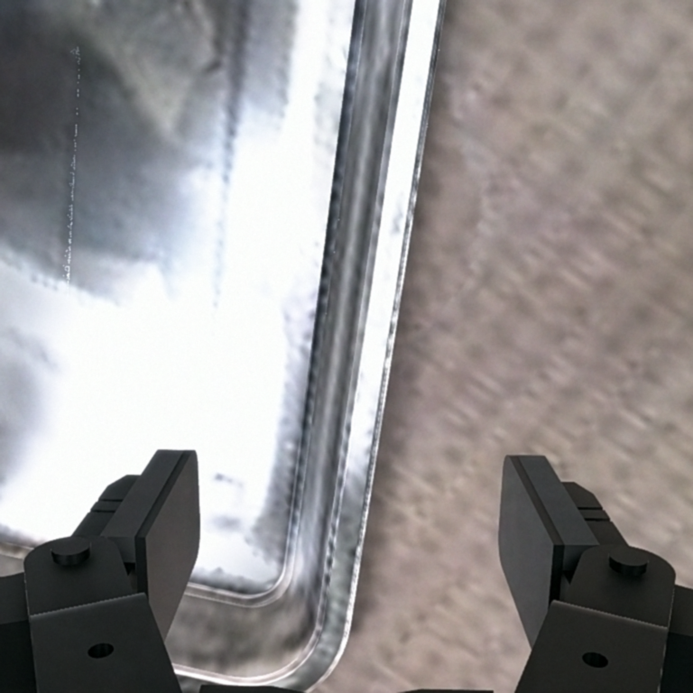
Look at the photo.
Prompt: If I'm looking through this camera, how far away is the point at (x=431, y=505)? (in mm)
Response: 215 mm

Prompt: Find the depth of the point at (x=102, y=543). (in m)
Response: 0.112 m

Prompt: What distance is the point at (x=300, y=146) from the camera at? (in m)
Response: 0.197 m

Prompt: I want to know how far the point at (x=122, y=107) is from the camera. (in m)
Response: 0.201 m

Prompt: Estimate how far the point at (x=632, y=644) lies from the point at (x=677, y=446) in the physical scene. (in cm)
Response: 12.9 cm

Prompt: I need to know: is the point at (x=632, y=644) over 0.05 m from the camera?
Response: yes

